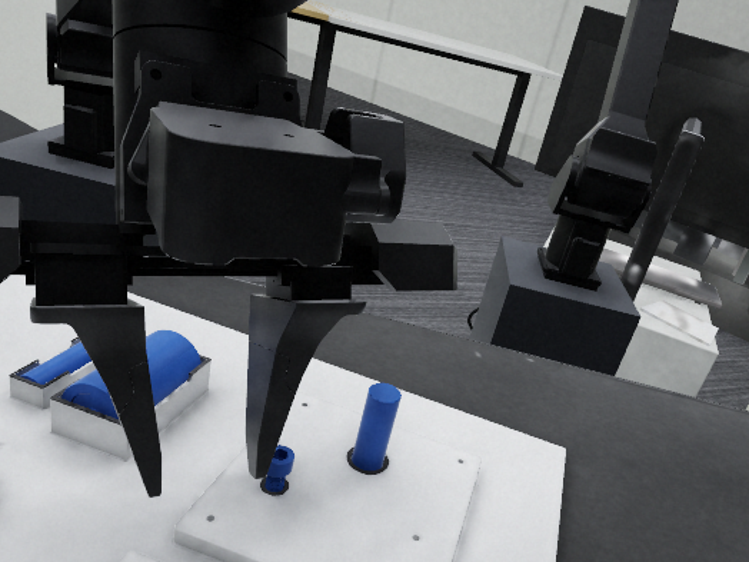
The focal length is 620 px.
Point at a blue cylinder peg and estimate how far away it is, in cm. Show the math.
Location: (375, 452)
Edges: (365, 470), (387, 383)
Size in the image = √((387 − 365)² + (470 − 383)²) = 90 px
Physical size ≈ 4.5 cm
Distance = focal length × physical size ÷ size in the image = 620 × 4.5 ÷ 90 = 31.0 cm
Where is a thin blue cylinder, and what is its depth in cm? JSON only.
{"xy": [70, 356], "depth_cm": 31.4}
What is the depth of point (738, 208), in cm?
130.6
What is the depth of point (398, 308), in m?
2.133
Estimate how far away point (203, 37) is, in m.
0.196
